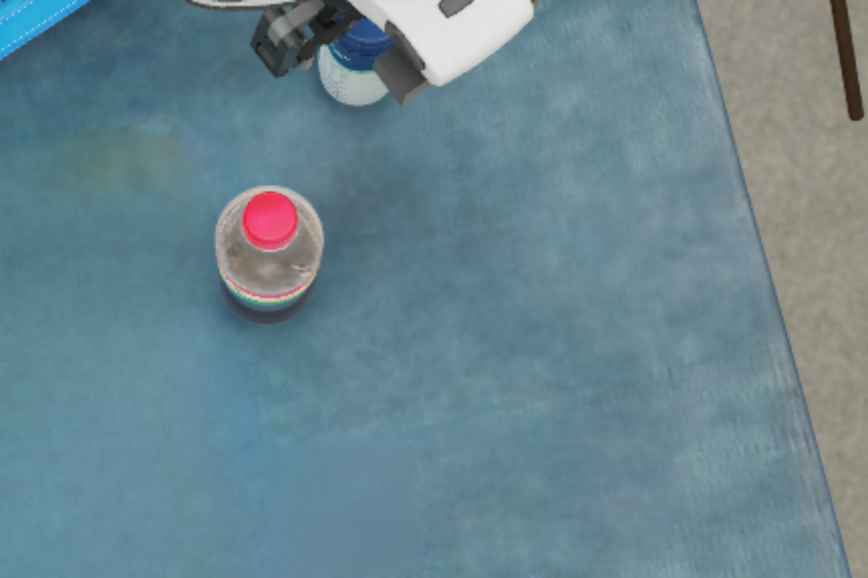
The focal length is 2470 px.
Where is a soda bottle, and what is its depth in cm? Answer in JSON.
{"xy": [258, 276], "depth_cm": 140.3}
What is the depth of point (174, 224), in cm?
159.6
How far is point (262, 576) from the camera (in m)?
1.57
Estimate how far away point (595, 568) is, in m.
1.57
